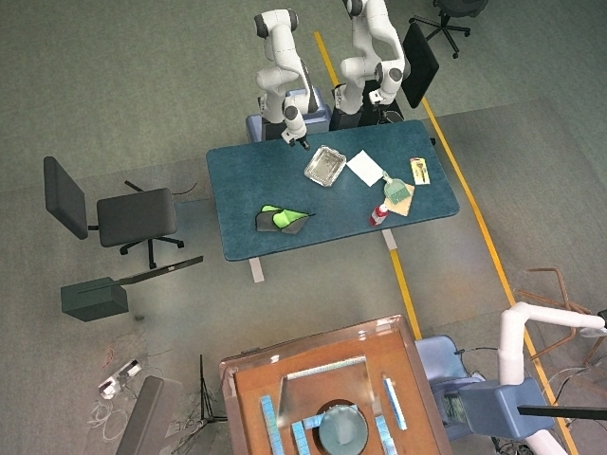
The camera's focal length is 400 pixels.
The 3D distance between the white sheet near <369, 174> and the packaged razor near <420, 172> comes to 0.33 m.
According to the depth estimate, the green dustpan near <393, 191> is 2.35 m from the camera.
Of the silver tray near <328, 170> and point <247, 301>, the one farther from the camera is point <247, 301>.
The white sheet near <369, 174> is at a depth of 2.42 m.
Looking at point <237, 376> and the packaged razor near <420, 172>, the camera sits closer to point <237, 376>.
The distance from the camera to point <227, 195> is 2.26 m.
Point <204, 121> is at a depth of 3.35 m.
